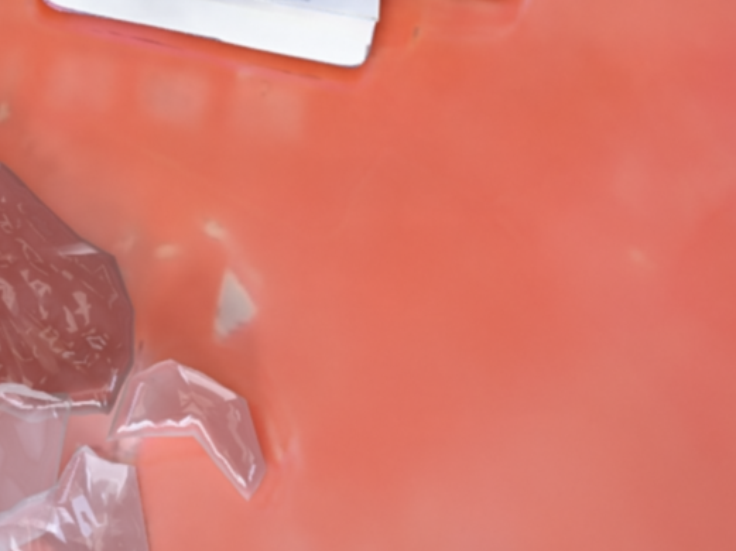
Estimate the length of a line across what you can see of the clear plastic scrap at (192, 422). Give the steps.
Physical span: about 9.5 cm
Opposite edges: (123, 393), (261, 451)
Apparent span = sqrt((261 - 123)^2 + (451 - 393)^2) = 150 px
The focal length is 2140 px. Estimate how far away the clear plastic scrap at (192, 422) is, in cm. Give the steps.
Depth = focal length * physical span / apparent span = 2140 * 9.5 / 150 = 135.5 cm
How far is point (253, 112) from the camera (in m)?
1.358
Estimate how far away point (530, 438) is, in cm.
133.2
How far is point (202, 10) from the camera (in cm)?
134.7
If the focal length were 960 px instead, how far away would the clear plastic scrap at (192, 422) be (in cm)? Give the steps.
Depth = focal length * physical span / apparent span = 960 * 9.5 / 150 = 60.8 cm
